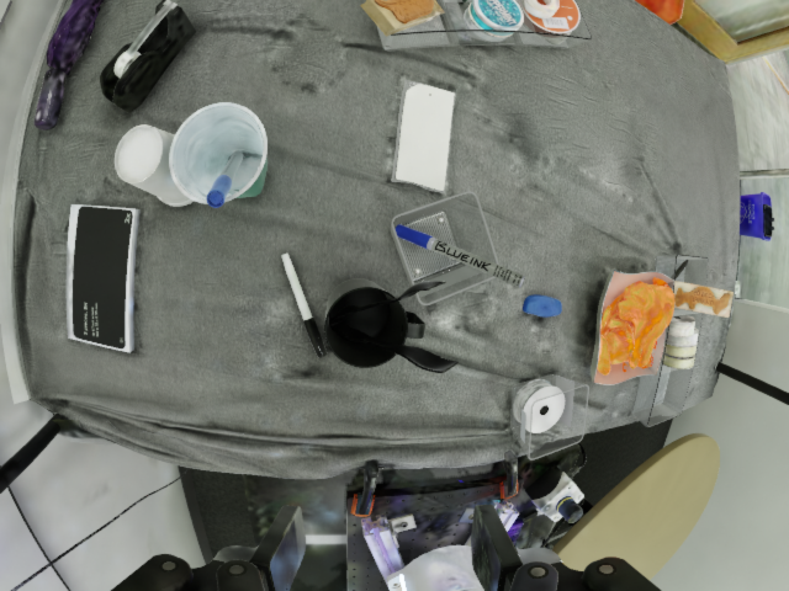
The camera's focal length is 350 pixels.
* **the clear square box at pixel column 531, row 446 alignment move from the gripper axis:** right: 8.2 in; down: 4.8 in
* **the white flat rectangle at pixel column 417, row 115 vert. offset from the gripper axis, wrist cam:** up: 13.0 in
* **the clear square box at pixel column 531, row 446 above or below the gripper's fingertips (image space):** above
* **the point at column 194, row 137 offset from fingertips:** left: 7.8 in; up: 10.0 in; forward: 6.5 in
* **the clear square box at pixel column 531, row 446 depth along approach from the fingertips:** 14.1 in
